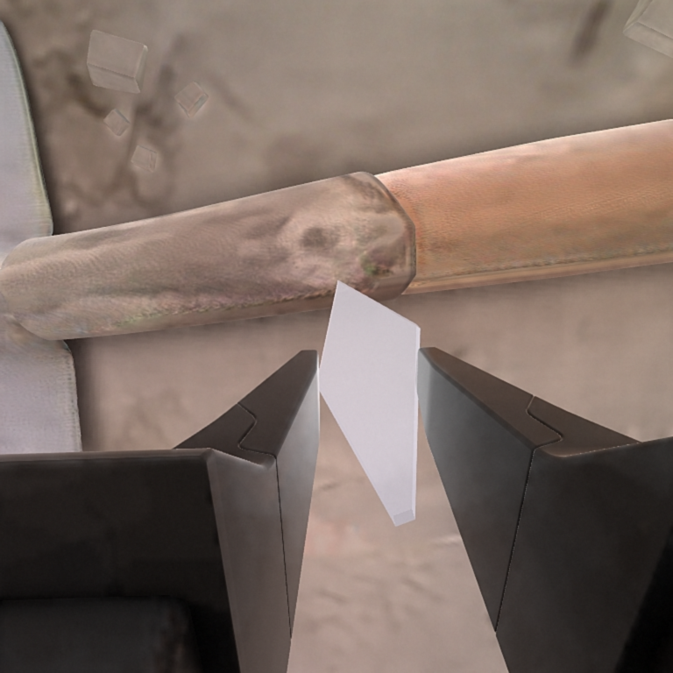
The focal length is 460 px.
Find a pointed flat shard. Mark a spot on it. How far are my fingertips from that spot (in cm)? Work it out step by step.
Where the fingertips would meet: pixel (359, 370), depth ≈ 11.1 cm
Pointed flat shard: pixel (362, 369), depth ≈ 10.8 cm
Ahead = object depth - fingertip depth = 10.8 - 11.1 = -0.3 cm
Right of the fingertips ≈ 0.0 cm
Down from the fingertips ≈ 0.0 cm
Total distance = √(ahead² + right² + down²) = √((-0.3)² + 0.0² + 0.0²) = 0.3 cm
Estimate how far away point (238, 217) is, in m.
0.14
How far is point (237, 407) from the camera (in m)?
0.07
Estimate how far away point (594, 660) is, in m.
0.05
